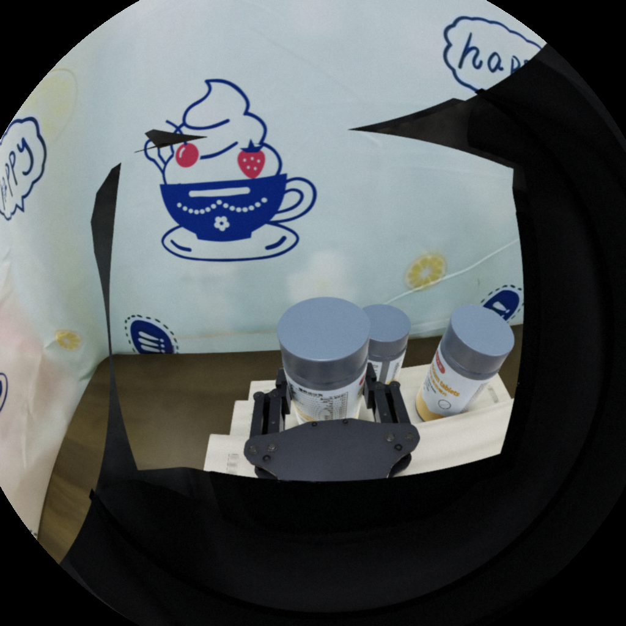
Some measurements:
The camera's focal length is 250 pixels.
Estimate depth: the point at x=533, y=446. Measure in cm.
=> It's 1.0 centimetres away.
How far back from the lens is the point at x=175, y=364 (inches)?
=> About 15.0 inches from the camera.
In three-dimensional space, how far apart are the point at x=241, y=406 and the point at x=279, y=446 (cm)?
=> Around 13.5 centimetres, point to point.
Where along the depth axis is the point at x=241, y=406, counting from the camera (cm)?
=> 23.1 centimetres, roughly.
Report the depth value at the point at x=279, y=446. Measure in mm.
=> Around 111 millimetres.
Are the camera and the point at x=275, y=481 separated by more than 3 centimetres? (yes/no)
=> No.
